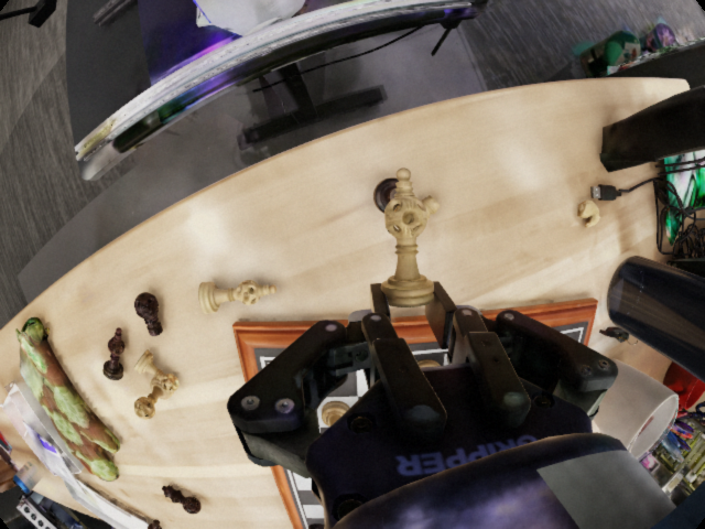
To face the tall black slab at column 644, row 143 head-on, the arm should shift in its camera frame up.
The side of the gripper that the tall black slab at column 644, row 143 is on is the right.
